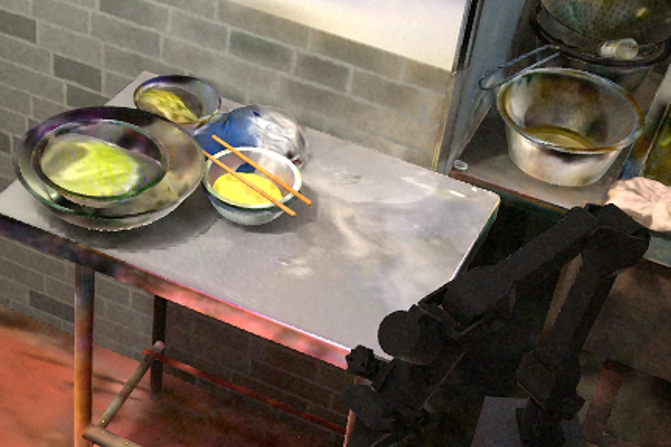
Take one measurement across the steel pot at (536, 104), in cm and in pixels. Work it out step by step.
Actual span ≈ 25.0 cm
Opposite edges: (506, 127), (644, 127)
Apparent span = 644 - 506 = 138 px
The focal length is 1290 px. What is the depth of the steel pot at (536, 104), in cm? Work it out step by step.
Distance from the camera = focal length · actual span / apparent span = 1290 · 25.0 / 138 = 233.7 cm
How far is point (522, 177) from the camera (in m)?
2.412
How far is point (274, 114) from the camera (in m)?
2.379
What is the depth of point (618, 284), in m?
2.453
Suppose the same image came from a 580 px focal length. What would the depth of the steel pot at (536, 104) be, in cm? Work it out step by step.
Distance from the camera = focal length · actual span / apparent span = 580 · 25.0 / 138 = 105.1 cm
